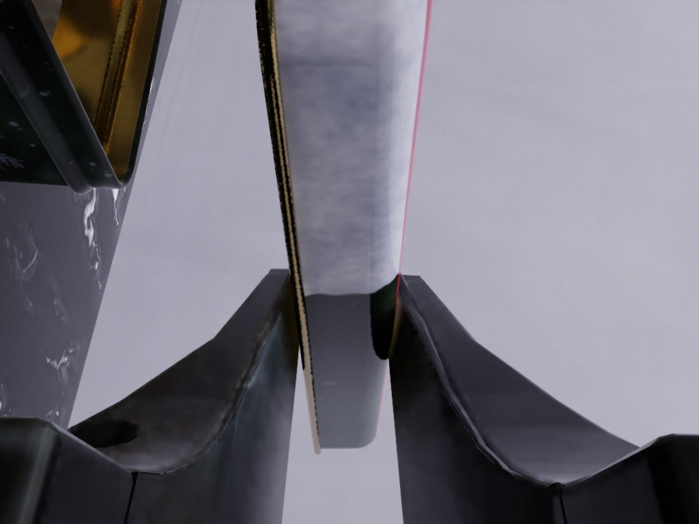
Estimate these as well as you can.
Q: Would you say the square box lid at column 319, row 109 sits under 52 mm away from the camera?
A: no
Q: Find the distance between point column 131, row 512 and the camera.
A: 51 mm
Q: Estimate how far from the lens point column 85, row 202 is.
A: 381 mm
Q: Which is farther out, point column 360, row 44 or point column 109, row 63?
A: point column 109, row 63
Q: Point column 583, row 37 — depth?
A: 610 mm
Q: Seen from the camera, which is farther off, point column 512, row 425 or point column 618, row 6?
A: point column 618, row 6
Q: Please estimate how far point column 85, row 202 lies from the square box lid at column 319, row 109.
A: 321 mm
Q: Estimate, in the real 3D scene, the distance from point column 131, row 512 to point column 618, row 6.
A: 651 mm
